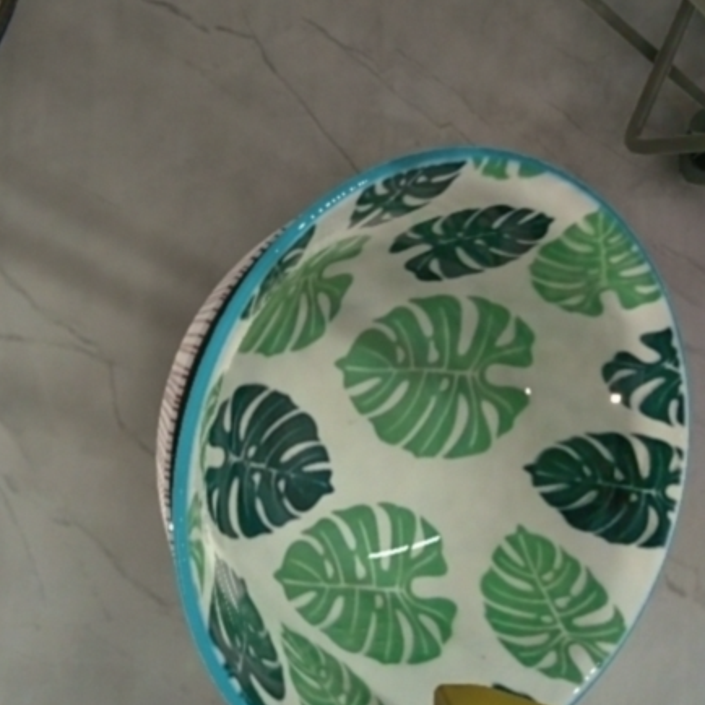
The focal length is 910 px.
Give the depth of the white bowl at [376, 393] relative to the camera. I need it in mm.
217 mm.
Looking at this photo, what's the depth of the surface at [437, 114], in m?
About 0.25 m.
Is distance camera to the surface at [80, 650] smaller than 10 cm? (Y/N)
N
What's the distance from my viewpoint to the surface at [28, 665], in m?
Roughly 0.21 m.
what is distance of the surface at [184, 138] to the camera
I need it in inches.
Close to 8 in.
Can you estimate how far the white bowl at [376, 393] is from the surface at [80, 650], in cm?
Best guess: 9 cm.
